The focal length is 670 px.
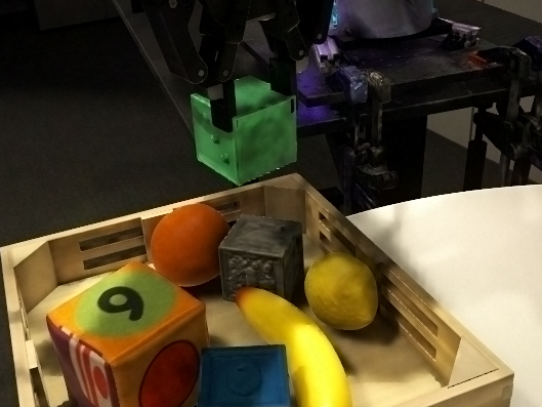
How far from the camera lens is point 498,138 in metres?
0.866

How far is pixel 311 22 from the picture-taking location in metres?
0.472

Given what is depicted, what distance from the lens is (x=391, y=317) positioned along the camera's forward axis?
52.9 centimetres

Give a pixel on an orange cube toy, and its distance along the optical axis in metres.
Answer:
(112, 377), 0.400 metres

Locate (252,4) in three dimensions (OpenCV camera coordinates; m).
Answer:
(-0.012, -0.125, 0.417)

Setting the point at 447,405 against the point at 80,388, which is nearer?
the point at 447,405

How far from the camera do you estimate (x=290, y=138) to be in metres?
0.484

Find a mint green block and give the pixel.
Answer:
(264, 138)

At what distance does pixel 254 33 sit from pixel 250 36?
0.017 metres

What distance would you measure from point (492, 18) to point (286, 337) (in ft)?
2.663

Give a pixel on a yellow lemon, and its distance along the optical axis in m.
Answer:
[328, 279], 0.503 m

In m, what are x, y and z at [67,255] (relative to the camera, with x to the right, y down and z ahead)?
(-0.180, 0.046, 0.587)

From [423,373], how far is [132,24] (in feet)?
2.986

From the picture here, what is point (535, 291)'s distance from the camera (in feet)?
1.860

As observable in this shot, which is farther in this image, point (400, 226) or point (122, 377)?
point (400, 226)

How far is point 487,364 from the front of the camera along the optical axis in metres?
0.423

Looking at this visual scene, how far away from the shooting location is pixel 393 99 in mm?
819

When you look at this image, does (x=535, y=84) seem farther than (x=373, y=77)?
Yes

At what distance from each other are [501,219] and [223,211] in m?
0.267

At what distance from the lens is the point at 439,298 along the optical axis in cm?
56.4
